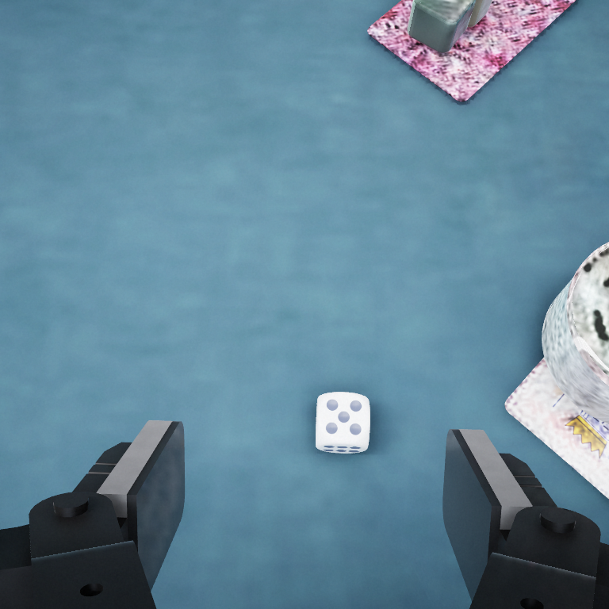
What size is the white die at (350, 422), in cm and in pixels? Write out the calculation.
Actual size ≈ 1.7 cm
Endpoints: (316, 422), (370, 422)
Apparent size = 370 - 316 = 54 px
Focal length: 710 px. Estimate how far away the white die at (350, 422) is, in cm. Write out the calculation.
Depth = focal length · actual size / apparent size = 710 · 1.7 / 54 = 22.4 cm
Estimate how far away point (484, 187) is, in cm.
28.4
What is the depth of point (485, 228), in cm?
27.7
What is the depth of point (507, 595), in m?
0.078
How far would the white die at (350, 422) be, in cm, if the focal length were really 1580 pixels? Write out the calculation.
Depth = focal length · actual size / apparent size = 1580 · 1.7 / 54 = 49.7 cm
